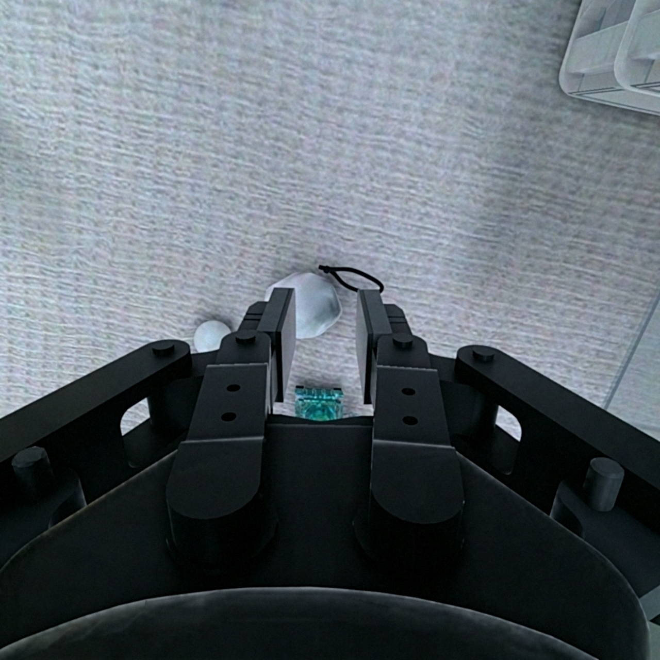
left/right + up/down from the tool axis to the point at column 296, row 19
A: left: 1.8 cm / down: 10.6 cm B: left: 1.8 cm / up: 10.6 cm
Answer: B
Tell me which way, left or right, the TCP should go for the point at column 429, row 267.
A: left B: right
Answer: B
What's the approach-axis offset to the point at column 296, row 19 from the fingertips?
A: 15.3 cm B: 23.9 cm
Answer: A
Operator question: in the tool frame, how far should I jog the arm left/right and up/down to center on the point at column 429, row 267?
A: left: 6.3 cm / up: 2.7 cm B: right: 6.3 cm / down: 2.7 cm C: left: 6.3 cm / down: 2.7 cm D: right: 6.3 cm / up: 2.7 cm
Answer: B
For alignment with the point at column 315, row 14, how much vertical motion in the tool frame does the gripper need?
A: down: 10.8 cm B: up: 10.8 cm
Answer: B
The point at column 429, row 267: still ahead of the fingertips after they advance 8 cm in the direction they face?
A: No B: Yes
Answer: B
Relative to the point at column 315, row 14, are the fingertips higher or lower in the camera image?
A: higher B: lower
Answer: B
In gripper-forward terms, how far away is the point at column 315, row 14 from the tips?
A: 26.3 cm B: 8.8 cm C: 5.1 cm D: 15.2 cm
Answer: D
